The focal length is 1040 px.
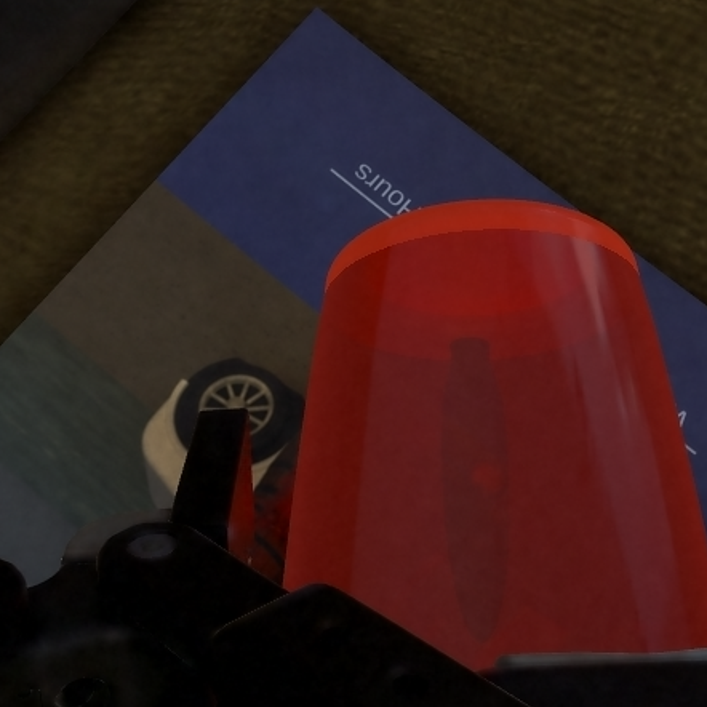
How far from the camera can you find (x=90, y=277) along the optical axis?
0.721 feet

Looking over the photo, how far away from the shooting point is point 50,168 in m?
0.244

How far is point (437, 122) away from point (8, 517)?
121 millimetres

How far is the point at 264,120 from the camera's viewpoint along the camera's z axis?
227 millimetres

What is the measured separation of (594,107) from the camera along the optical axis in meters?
0.236

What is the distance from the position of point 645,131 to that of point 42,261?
0.455 feet

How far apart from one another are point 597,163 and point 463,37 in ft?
0.142

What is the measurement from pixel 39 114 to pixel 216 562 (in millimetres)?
170

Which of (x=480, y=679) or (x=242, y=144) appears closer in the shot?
(x=480, y=679)

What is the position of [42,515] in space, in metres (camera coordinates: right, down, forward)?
(-0.062, 0.032, 0.210)

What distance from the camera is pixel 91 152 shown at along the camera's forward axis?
24.4 cm

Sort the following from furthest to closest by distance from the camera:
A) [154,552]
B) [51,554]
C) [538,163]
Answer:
[538,163]
[51,554]
[154,552]

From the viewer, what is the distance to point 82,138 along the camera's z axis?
24.5cm

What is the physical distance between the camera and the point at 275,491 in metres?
0.210

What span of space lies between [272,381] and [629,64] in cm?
10.9

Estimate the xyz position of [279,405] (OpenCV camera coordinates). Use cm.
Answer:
(-1.5, 1.1, 21.4)

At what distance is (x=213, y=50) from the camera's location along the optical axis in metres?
0.247

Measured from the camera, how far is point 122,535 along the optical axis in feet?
0.372

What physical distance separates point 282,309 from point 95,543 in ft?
0.334

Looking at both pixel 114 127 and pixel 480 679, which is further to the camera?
pixel 114 127

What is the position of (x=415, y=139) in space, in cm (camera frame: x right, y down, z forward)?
(1.3, -4.6, 22.6)

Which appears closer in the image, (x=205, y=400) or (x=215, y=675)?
(x=215, y=675)

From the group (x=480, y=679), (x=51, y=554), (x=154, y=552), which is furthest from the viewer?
(x=51, y=554)
